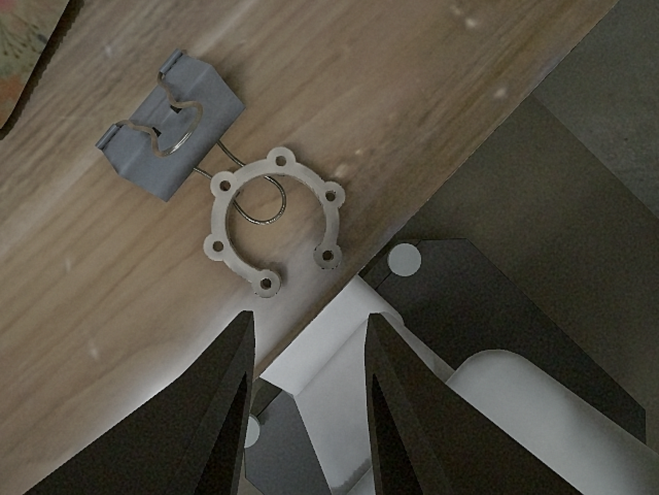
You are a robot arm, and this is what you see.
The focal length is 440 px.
Query: what depth is pixel (x=72, y=236) at
I need it in centimeters.
Result: 17.8 cm
Query: From where the camera is, is pixel (x=472, y=421) the more distant one compared to pixel (x=378, y=172)?
Result: no
Query: What depth would a depth sensor at the camera report for pixel (x=291, y=491)? I need it in centimeters.
Result: 80.5 cm
Query: Tell me the distance from the viewpoint to pixel (x=392, y=216). I need it in centimeters.
Result: 18.4 cm
